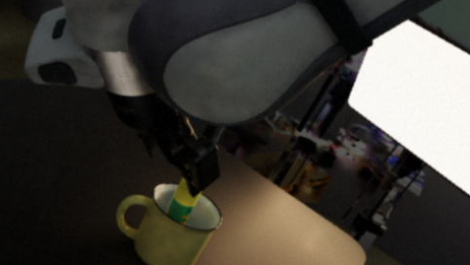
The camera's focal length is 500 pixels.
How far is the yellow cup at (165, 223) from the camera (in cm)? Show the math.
True span ≈ 11.5 cm
Endpoints: (127, 197), (203, 248)
Span in the image = sqrt((203 - 127)^2 + (248 - 197)^2) = 92 px
Distance from the camera = focal length * true span / span in the image = 500 * 11.5 / 92 = 62.5 cm
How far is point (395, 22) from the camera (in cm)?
24.0
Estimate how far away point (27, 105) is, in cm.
82.4
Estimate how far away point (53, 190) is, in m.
0.68
